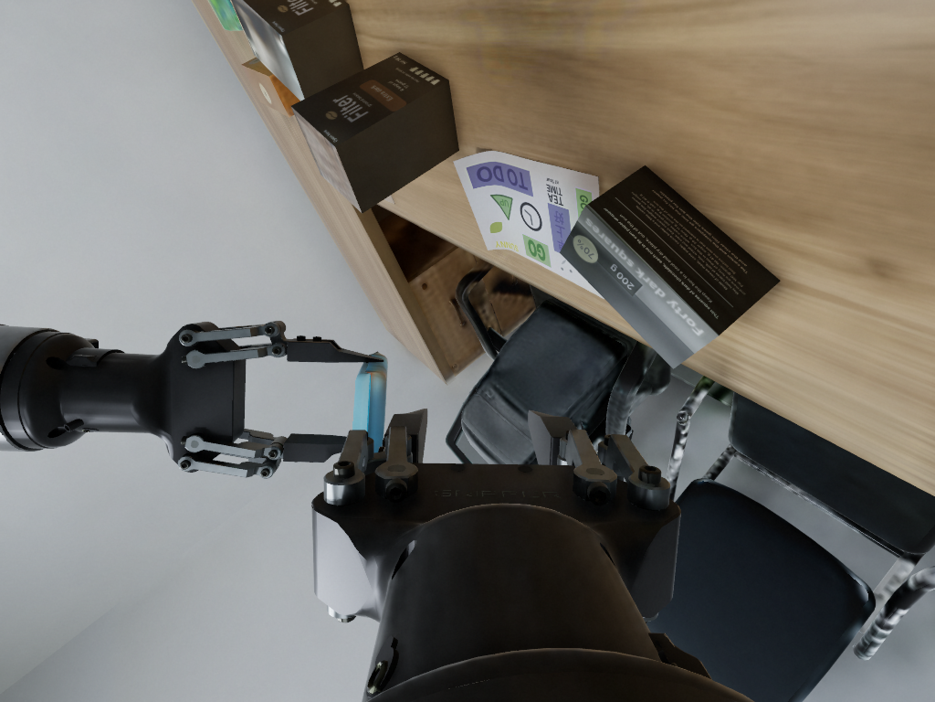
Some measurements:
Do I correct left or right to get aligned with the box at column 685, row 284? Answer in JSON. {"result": "right"}
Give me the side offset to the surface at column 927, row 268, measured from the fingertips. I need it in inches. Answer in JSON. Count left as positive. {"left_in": -9.7}
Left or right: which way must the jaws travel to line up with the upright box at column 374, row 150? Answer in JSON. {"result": "left"}
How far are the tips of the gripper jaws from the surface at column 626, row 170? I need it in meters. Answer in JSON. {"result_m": 0.263}
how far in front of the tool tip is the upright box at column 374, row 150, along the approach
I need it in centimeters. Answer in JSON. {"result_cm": 29.8}
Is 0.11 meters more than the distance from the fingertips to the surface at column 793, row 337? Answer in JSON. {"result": false}
